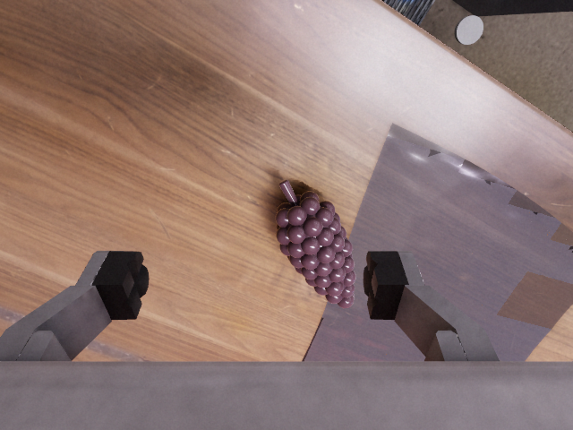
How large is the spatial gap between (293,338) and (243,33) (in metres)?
0.335

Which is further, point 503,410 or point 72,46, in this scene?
point 72,46

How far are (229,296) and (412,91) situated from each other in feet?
0.932

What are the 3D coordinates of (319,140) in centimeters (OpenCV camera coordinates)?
(3.0, -6.9, 34.9)

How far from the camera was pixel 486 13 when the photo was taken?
99.3 centimetres

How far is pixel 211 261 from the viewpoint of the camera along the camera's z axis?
0.409 meters

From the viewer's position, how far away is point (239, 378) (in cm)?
8.3

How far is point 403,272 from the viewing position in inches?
4.73

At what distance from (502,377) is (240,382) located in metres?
0.058

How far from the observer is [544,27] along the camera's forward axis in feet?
3.547

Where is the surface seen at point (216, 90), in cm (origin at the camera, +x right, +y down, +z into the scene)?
(-6.1, -10.8, 33.1)

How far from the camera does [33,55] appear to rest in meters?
0.319

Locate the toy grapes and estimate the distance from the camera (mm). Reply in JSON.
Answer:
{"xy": [321, 256], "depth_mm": 332}

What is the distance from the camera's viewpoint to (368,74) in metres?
0.324

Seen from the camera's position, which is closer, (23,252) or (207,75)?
(207,75)

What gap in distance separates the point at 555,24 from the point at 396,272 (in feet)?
4.358

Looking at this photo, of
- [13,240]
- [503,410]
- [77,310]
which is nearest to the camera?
[503,410]

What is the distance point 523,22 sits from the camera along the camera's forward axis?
42.38 inches
